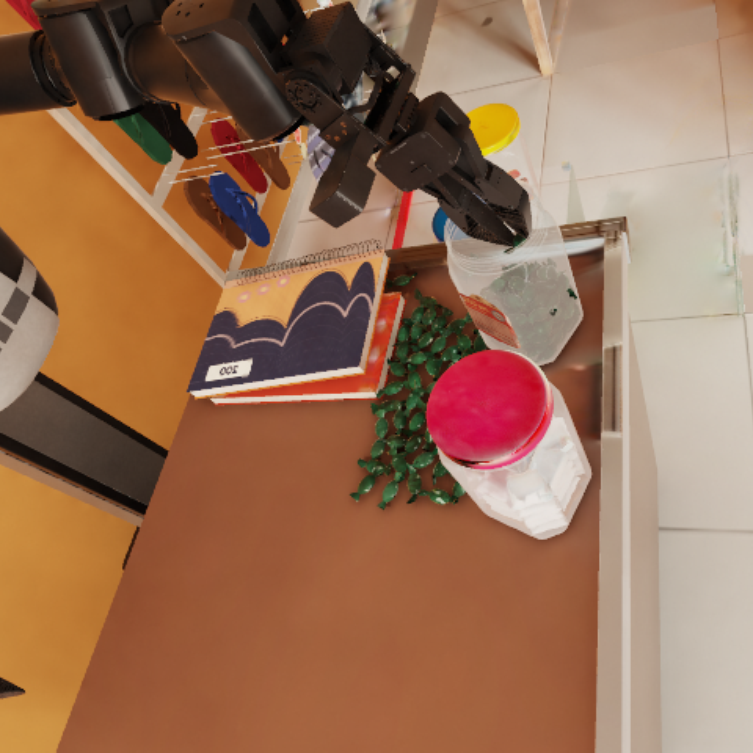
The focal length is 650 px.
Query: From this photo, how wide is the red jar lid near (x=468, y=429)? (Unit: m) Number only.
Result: 0.114
